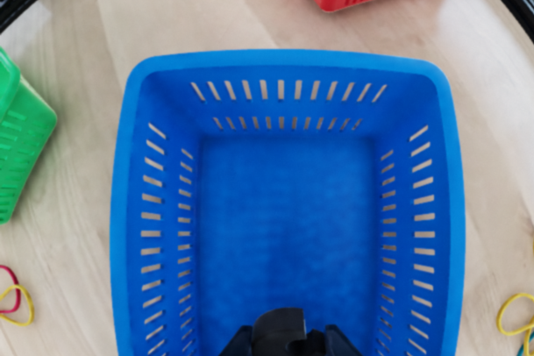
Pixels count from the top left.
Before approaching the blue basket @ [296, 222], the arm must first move 0 centimetres to the right and 3 centimetres up.
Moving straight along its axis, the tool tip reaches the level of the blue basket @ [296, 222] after 5 centimetres.
